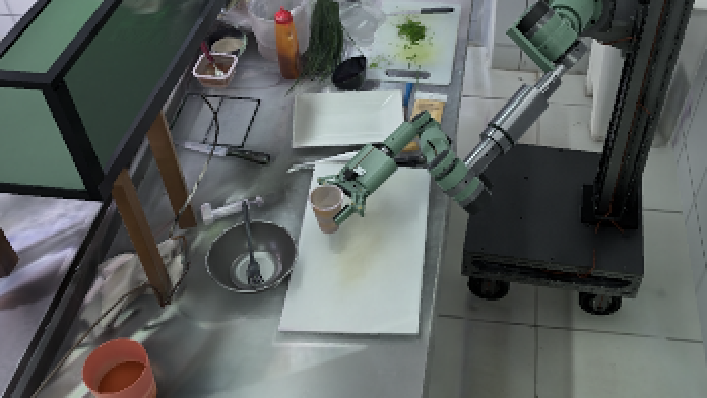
Looking at the round metal bowl at (230, 269) and the white cutting board at (399, 55), what sits nearer the lens is the round metal bowl.
A string stretched from the beige cup at (322, 197) to point (293, 246) would measure 0.4 ft.
The orange squeeze bottle at (285, 59) appears at a camera distance of 7.4 ft.
Along the camera's viewing axis, the white rectangular platter at (362, 112) is 7.2 ft out.
The depth of point (198, 135) is 7.2 ft.
